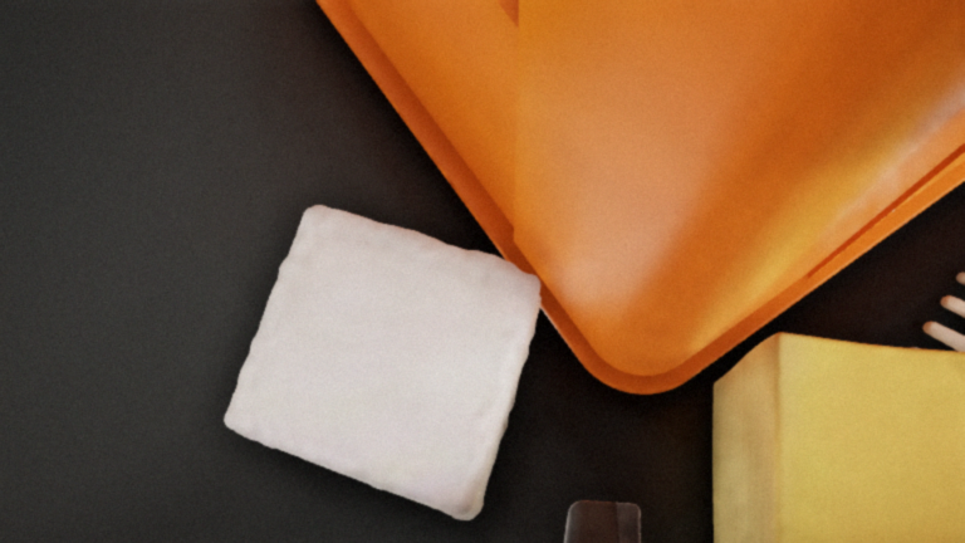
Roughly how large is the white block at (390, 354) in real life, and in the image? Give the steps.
Actual span ≈ 3.4 cm
Edge pixels: (266, 307), (515, 402)
Apparent span = sqrt((515 - 266)^2 + (402 - 307)^2) = 267 px
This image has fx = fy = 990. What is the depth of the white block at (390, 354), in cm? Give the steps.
Distance = focal length * actual span / apparent span = 990 * 3.4 / 267 = 12.6 cm
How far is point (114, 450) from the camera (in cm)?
14.9
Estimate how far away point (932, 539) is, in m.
0.111
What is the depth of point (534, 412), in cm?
15.0
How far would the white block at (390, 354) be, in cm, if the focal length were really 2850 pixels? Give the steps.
Distance = focal length * actual span / apparent span = 2850 * 3.4 / 267 = 36.3 cm
